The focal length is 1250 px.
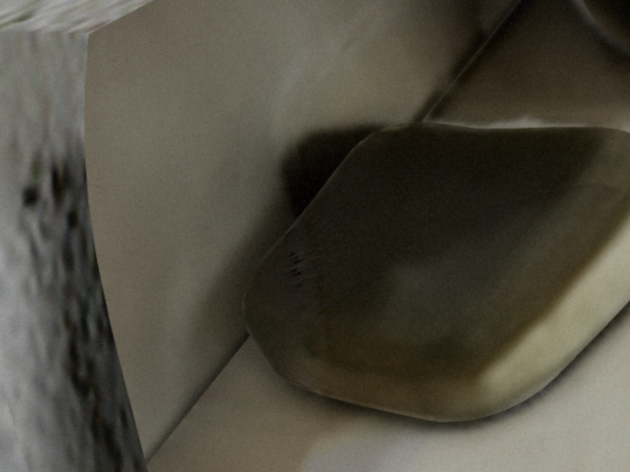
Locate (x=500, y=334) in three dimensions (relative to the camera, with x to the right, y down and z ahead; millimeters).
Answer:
(28, 15, 187)

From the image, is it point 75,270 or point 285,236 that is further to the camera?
point 285,236

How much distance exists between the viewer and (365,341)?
0.20 meters

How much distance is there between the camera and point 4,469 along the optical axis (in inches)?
2.75

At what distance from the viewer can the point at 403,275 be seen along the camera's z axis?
205 millimetres

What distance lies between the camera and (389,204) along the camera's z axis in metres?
0.22

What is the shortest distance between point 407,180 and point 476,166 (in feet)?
0.04

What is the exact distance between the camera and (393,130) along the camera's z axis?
0.779 feet

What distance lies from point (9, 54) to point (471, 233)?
5.04 inches

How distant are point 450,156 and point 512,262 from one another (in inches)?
1.36

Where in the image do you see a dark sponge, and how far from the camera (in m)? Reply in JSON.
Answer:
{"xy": [571, 223], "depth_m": 0.194}

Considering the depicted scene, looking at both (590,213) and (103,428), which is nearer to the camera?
(103,428)

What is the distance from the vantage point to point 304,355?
0.21 meters

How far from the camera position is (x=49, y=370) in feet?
0.26

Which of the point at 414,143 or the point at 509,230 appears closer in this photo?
the point at 509,230

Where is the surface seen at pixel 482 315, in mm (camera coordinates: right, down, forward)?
(26, 12, 189)

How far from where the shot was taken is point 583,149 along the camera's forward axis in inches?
8.07
